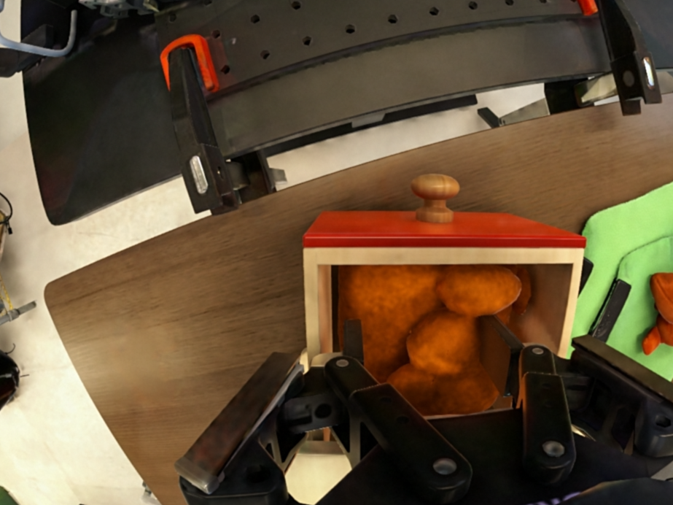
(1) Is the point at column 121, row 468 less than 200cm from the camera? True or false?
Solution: True.
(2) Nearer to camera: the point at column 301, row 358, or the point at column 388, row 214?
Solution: point at column 388, row 214
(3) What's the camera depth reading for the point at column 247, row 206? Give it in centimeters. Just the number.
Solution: 23.0
